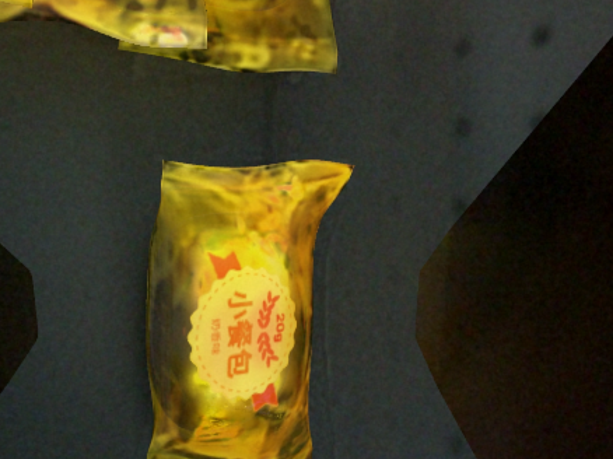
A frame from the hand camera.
(1) the move, not forward, that aims the claw at the bun packet seen at (214, 302)? Measure in millimetres. Leave out the unit. Count right and up as positive.
Solution: -9, -44
(2) Along the approach vector, what's the offset from the TCP to the bun packet seen at (214, 302)? Measure in millimetres. Leave out the unit.
Solution: 86
